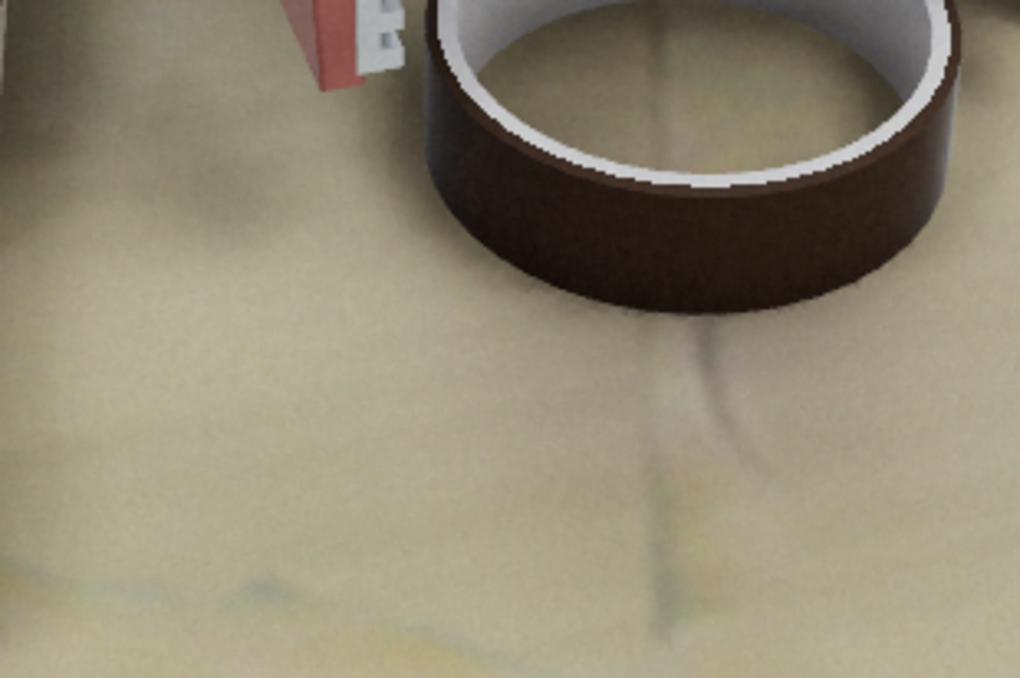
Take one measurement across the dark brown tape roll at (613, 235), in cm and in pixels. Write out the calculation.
Actual size: about 4.7 cm
Edges: (425, 92), (957, 92)
Size in pixels = 957 - 425 = 532 px
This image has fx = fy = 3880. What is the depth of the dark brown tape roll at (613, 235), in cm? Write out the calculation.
Distance = focal length * actual size / size in pixels = 3880 * 4.7 / 532 = 34.3 cm
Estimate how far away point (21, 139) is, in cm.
35.4
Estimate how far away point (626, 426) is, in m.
0.328
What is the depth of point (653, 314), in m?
0.339
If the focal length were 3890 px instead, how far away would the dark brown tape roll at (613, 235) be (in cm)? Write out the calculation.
Distance = focal length * actual size / size in pixels = 3890 * 4.7 / 532 = 34.4 cm
